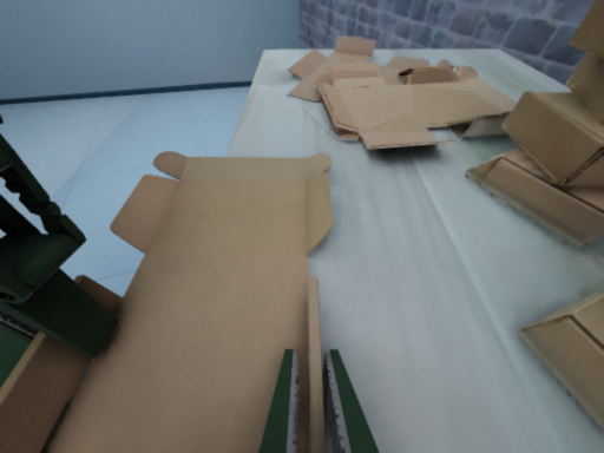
What depth does the camera see the stacked box at pixel (533, 117) at?
(A) 43.7 centimeters
(B) 21.7 centimeters
(C) 87.7 centimeters
=> B
which is deeper pixel (386, 340) or the brown cardboard sheet at pixel (425, 99)
(A) pixel (386, 340)
(B) the brown cardboard sheet at pixel (425, 99)
=> B
The cardboard blank at pixel (376, 107) or pixel (1, 413), farther from camera?
(A) pixel (1, 413)
(B) the cardboard blank at pixel (376, 107)
=> B
Based on this photo, what's the distance between the stacked box at pixel (533, 117) and pixel (549, 291)?
(A) 6.8 centimeters
(B) 10.5 centimeters
(C) 4.3 centimeters
(D) 16.4 centimeters
=> D
Is pixel (578, 236) or is pixel (112, 236) the farther one from the camera?
(A) pixel (578, 236)
(B) pixel (112, 236)
=> B
Give me the depth of pixel (463, 224).
(A) 22.0 centimeters
(B) 7.2 centimeters
(C) 4.1 centimeters
(D) 12.6 centimeters
=> A
